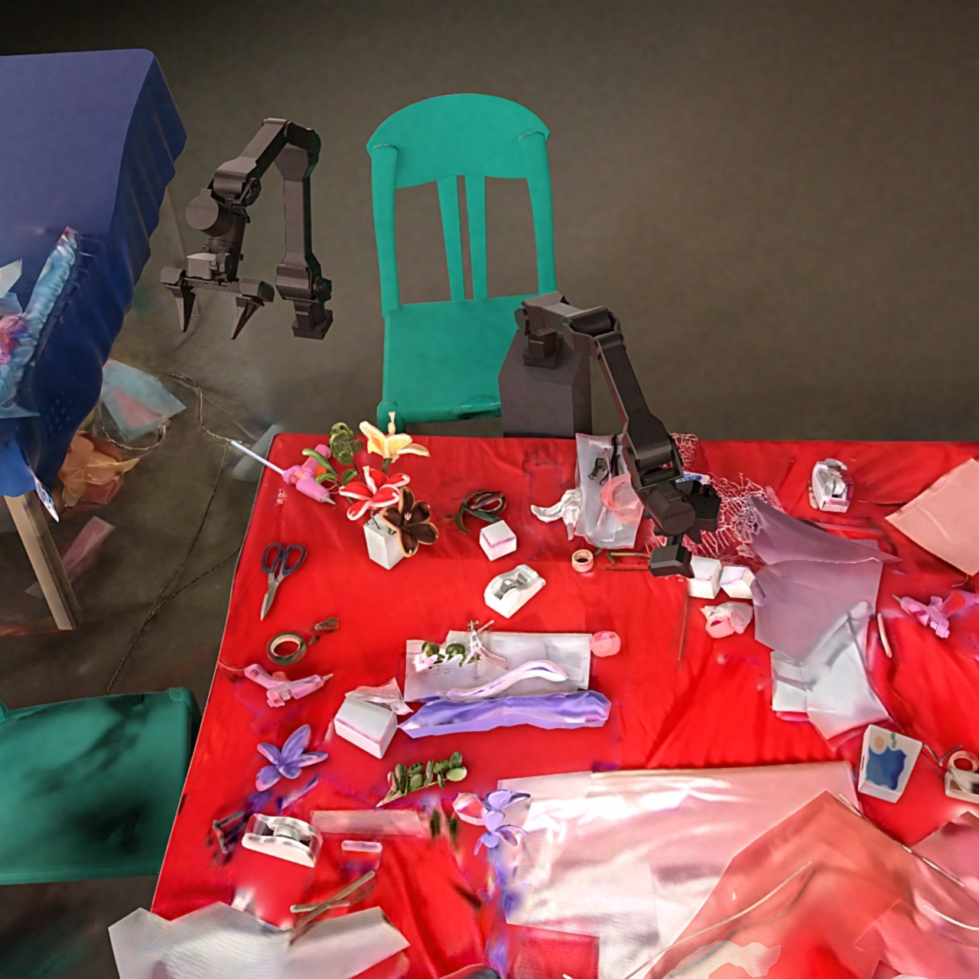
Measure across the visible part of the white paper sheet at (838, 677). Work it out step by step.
Real span ≈ 10.5 cm
Endpoints: (806, 685), (867, 671)
Apparent span = √((867 - 806)² + (685 - 671)²) = 63 px
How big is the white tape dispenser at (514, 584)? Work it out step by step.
Real span ≈ 9.6 cm
Endpoints: (491, 607), (532, 569)
Apparent span = √((532 - 491)² + (607 - 569)²) = 56 px
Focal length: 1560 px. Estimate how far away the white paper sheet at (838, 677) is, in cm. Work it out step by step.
Distance from the camera = focal length × real span / apparent span = 1560 × 10.5 / 63 = 260.0 cm
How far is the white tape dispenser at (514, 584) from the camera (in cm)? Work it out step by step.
Distance from the camera = focal length × real span / apparent span = 1560 × 9.6 / 56 = 267.4 cm
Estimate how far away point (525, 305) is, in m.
2.783
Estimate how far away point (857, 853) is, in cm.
225.0
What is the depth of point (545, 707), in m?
2.429
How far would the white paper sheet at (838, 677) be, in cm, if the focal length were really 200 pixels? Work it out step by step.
Distance from the camera = focal length × real span / apparent span = 200 × 10.5 / 63 = 33.3 cm
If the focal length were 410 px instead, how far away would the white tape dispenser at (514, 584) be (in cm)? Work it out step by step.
Distance from the camera = focal length × real span / apparent span = 410 × 9.6 / 56 = 70.3 cm
